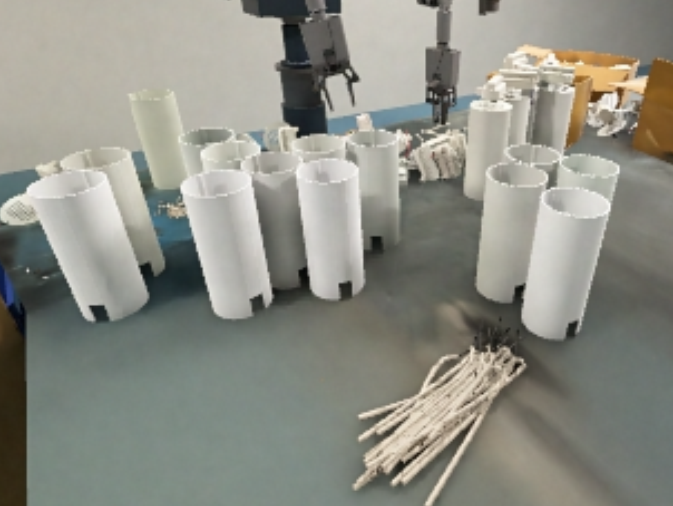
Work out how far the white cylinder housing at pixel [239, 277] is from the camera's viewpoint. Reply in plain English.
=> Roughly 68.0 cm from the viewpoint.
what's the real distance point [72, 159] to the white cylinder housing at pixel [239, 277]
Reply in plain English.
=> I'd say 30.5 cm.
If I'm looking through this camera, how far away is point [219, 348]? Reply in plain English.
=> Point [219, 348] sits about 66.9 cm away.
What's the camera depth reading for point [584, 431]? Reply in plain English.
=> Close to 48.4 cm.
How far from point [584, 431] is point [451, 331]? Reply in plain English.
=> 21.5 cm
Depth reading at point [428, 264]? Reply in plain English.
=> That's 78.6 cm.
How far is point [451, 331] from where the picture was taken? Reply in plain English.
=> Close to 64.4 cm.
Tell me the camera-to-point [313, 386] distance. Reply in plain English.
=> Maybe 59.2 cm.
